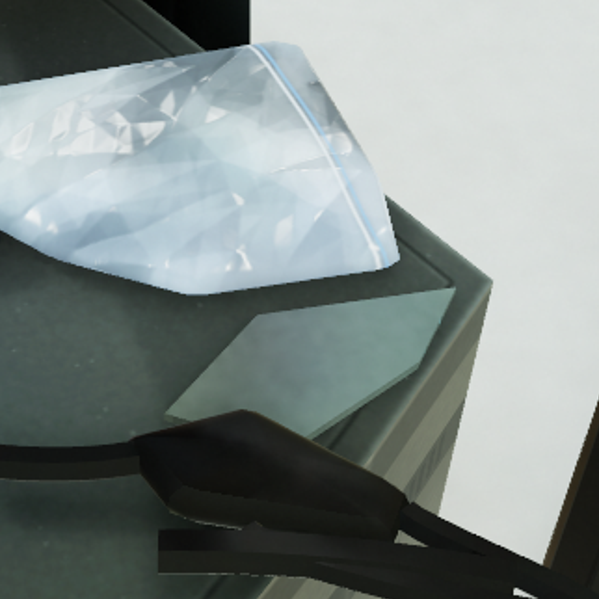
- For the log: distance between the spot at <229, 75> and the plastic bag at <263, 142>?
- 3.9 centimeters
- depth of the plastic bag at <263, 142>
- 52.1 centimeters
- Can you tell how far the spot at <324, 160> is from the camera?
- 52.0 centimeters
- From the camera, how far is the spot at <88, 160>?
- 50.8 centimeters
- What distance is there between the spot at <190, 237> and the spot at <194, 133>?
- 4.8 centimeters
